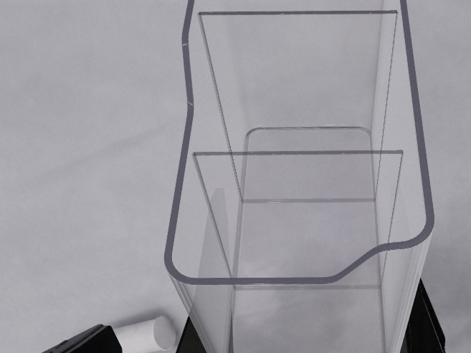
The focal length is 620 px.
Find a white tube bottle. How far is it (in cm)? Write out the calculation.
Location: (163, 338)
Opposite edges: (142, 322), (150, 352)
Size in pixels = √((150 − 142)² + (352 − 322)²) = 31 px
True size ≈ 2.3 cm
Depth = focal length × true size ÷ size in pixels = 620 × 2.3 ÷ 31 = 46.0 cm
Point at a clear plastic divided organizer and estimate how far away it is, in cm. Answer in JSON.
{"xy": [254, 244], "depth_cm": 20.9}
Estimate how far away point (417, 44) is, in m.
0.345
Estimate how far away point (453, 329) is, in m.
0.418
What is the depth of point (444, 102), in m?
0.356
